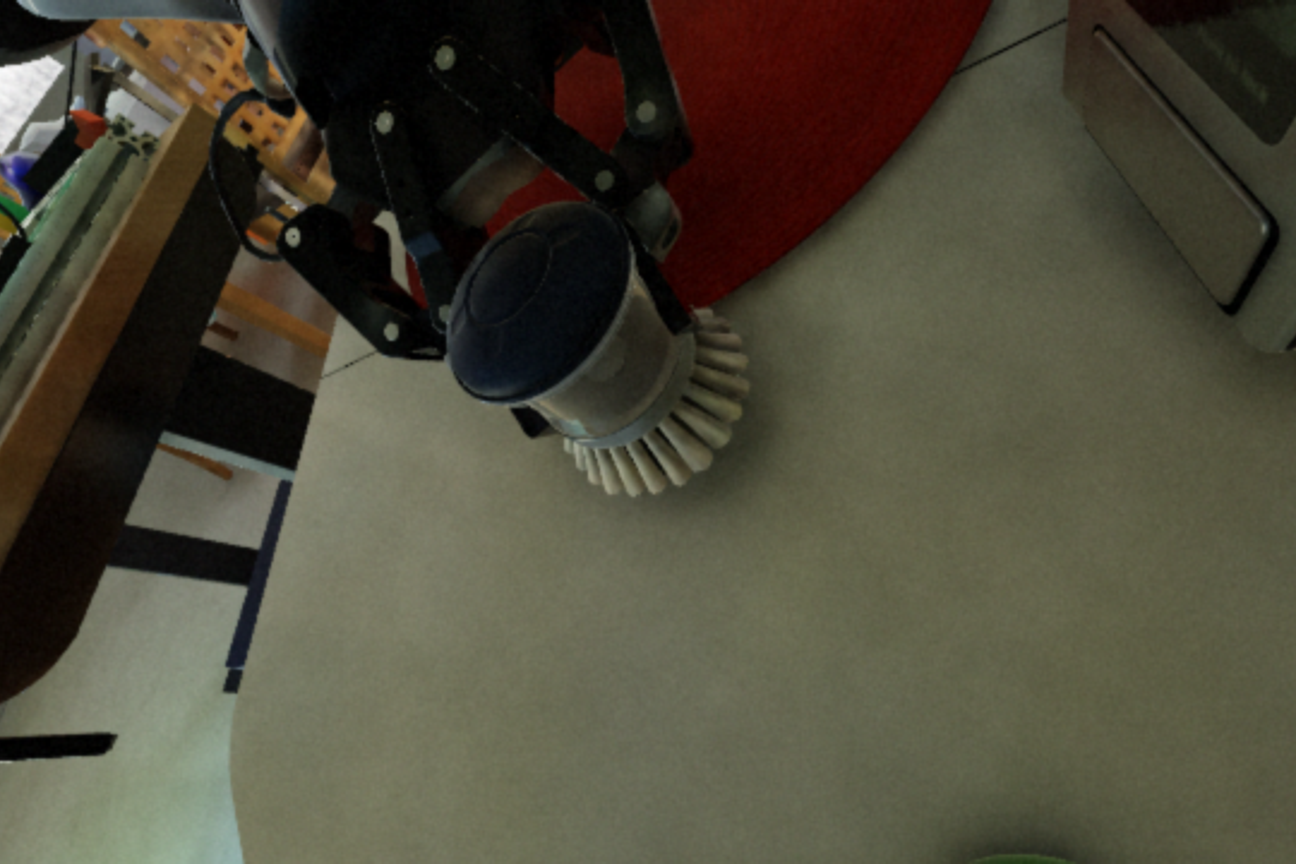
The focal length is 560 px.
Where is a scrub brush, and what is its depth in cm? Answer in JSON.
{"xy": [522, 320], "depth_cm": 12.6}
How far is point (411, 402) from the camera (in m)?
0.317
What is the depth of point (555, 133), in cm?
15.0
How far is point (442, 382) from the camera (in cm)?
30.8
